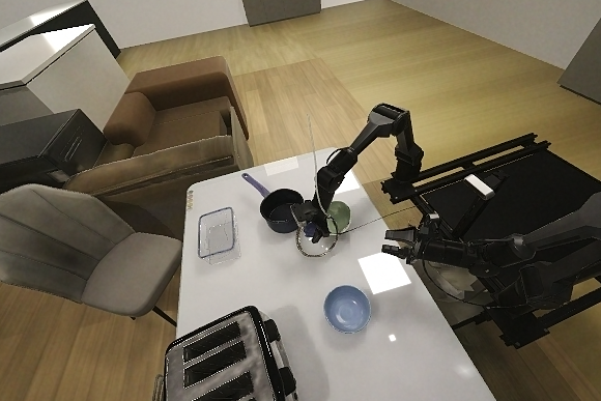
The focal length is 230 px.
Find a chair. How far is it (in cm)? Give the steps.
Location: (46, 242)
Edges: (70, 300), (98, 200)
Span in pixels = √((98 - 70)² + (300 - 200)²) = 104 px
Actual span ≈ 48.7 cm
Distance from the camera = focal length · actual span / span in pixels = 230 · 48.7 / 104 = 107.7 cm
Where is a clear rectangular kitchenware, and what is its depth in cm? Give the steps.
Location: (209, 234)
Edges: (197, 233), (238, 233)
Span in pixels = 238 - 197 = 41 px
Actual span ≈ 14.5 cm
Distance from the camera = focal length · actual span / span in pixels = 230 · 14.5 / 41 = 81.3 cm
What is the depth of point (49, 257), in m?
1.061
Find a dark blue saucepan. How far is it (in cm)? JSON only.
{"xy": [270, 203], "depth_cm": 93.0}
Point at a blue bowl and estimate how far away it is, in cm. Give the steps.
Location: (341, 310)
Edges: (323, 309), (370, 309)
Span in pixels = 370 - 323 = 47 px
Actual span ≈ 13.5 cm
Distance from the camera = focal length · actual span / span in pixels = 230 · 13.5 / 47 = 66.1 cm
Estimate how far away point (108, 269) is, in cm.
120.1
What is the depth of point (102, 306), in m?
1.090
